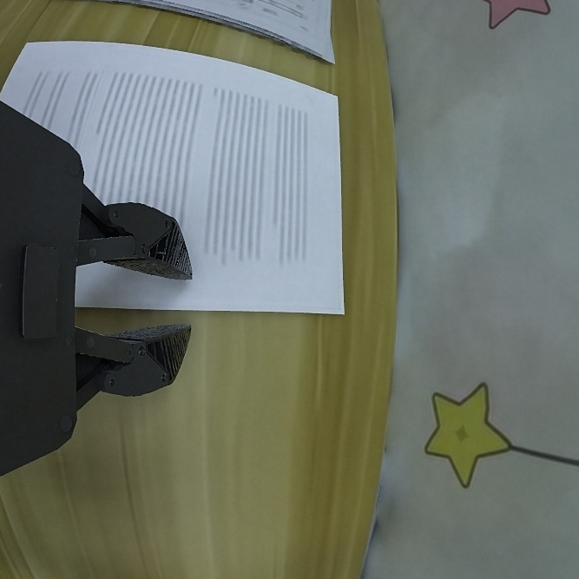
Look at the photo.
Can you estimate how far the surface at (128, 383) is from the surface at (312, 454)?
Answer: 19.1 centimeters.
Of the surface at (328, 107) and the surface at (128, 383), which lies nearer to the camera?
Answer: The surface at (128, 383).
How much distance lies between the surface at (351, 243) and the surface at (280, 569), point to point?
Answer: 33.0 centimeters.
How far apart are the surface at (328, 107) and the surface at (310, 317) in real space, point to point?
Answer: 19.9 centimeters.
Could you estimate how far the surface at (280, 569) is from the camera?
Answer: 22.6 centimeters.
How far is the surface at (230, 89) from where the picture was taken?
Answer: 22.1 centimeters.
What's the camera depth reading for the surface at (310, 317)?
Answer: 25.1 centimeters.
